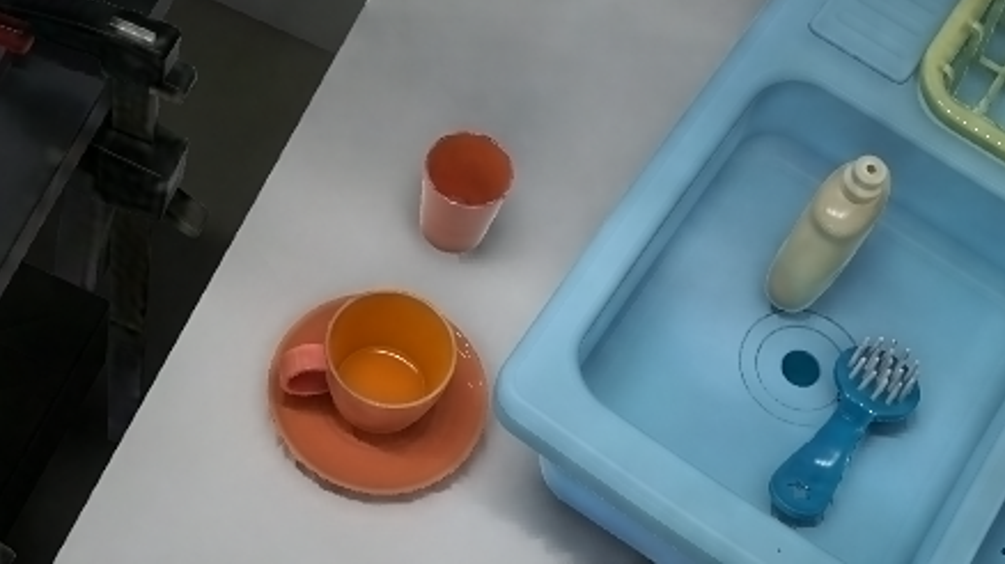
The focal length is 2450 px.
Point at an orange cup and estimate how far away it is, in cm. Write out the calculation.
Location: (395, 370)
Opposite edges: (332, 401), (442, 311)
Span in pixels = √((442 - 332)² + (401 - 311)²) = 142 px
True span ≈ 6.1 cm
Distance from the camera = focal length · true span / span in pixels = 2450 · 6.1 / 142 = 105.2 cm
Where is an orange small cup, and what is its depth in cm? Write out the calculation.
Location: (455, 207)
Opposite edges: (432, 244), (486, 136)
Span in pixels = √((486 - 432)² + (244 - 136)²) = 121 px
True span ≈ 5.9 cm
Distance from the camera = focal length · true span / span in pixels = 2450 · 5.9 / 121 = 119.5 cm
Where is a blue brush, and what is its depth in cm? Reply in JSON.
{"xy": [854, 374], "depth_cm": 107.3}
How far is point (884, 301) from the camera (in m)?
1.120
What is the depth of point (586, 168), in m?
1.181
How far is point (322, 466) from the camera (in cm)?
106.9
